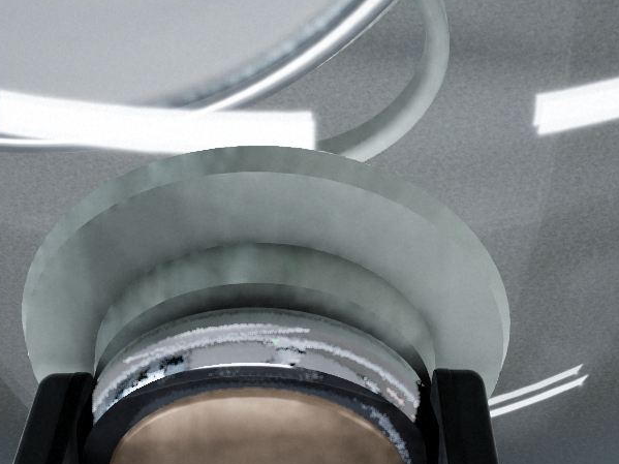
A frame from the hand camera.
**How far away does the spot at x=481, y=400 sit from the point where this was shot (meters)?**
0.110

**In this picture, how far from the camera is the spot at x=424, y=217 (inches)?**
4.3

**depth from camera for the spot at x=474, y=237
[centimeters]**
11.6

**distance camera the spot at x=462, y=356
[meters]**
0.125

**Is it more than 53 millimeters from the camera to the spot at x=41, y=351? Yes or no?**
yes

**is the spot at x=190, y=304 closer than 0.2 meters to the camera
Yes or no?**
yes

